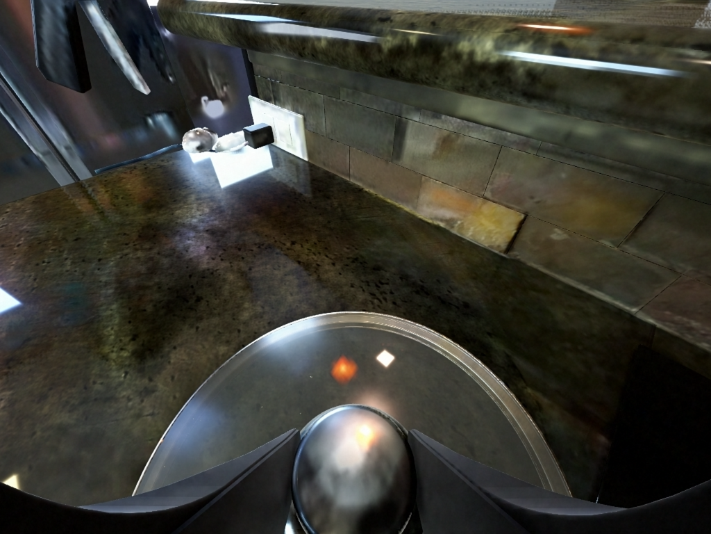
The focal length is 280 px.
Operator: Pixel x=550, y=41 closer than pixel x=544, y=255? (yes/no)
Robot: Yes
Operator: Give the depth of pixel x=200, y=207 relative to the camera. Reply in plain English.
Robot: In this image, the depth of pixel x=200, y=207 is roughly 12.6 in.
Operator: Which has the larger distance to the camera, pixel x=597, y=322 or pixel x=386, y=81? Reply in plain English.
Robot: Of the pair pixel x=597, y=322 and pixel x=386, y=81, the one farther out is pixel x=386, y=81.
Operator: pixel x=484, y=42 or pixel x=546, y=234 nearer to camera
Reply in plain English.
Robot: Of pixel x=484, y=42 and pixel x=546, y=234, the camera is closer to pixel x=484, y=42.
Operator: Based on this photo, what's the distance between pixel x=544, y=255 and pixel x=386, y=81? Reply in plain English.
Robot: The distance from pixel x=544, y=255 to pixel x=386, y=81 is 8.0 in.
